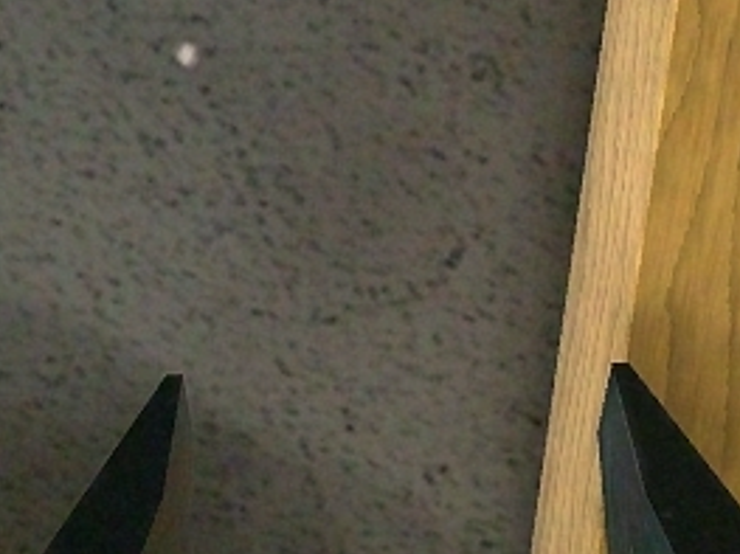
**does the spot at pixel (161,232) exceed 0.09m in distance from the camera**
Yep.

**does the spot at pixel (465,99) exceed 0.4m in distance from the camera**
Nope.

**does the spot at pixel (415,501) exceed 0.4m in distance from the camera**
Nope.

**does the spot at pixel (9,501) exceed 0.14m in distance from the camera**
Yep.

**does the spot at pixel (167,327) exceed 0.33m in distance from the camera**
Nope.

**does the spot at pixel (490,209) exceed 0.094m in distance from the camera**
Yep.

